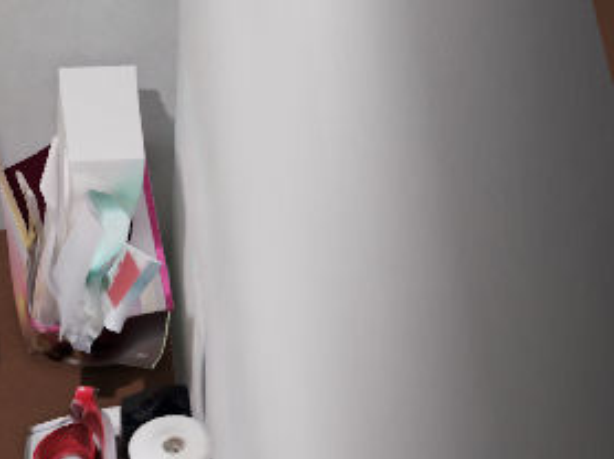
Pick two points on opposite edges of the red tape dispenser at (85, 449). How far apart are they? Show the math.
Actual size ≈ 10.5 cm
Opposite edges: (35, 449), (114, 449)
Size in the image = 114 − 35 = 79 px
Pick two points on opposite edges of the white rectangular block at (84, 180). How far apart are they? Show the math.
Actual size ≈ 35.1 cm
Opposite edges: (74, 68), (98, 335)
Size in the image = √((98 − 74)² + (335 − 68)²) = 268 px
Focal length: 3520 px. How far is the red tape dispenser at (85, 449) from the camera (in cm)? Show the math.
Depth = focal length × actual size ÷ size in the image = 3520 × 10.5 ÷ 79 = 467.8 cm
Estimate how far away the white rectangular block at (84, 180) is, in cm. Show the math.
Depth = focal length × actual size ÷ size in the image = 3520 × 35.1 ÷ 268 = 461.0 cm
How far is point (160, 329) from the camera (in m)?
4.605
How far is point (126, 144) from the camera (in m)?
4.462
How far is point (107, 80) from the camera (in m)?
4.546
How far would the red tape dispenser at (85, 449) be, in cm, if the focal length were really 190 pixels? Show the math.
Depth = focal length × actual size ÷ size in the image = 190 × 10.5 ÷ 79 = 25.3 cm
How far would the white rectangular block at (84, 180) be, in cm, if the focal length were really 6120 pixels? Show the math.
Depth = focal length × actual size ÷ size in the image = 6120 × 35.1 ÷ 268 = 801.5 cm
